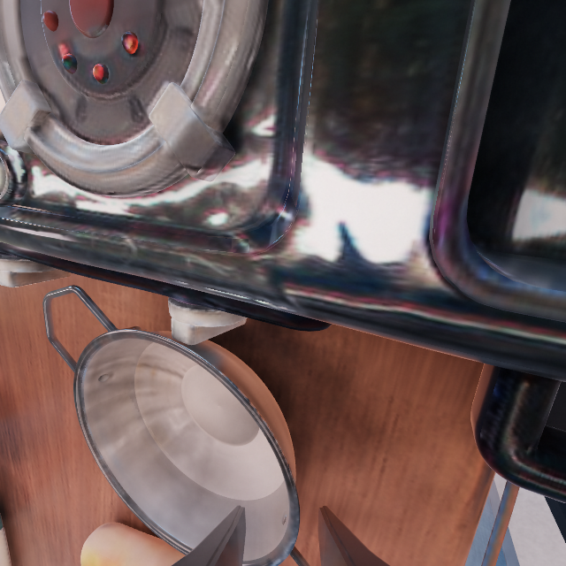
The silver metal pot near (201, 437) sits 14.4 centimetres from the camera.
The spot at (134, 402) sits 14.1 centimetres from the camera.
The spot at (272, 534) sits 10.8 centimetres from the camera.
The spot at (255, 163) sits 6.6 centimetres from the camera.
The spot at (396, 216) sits 5.3 centimetres from the camera.
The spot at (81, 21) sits 6.8 centimetres from the camera.
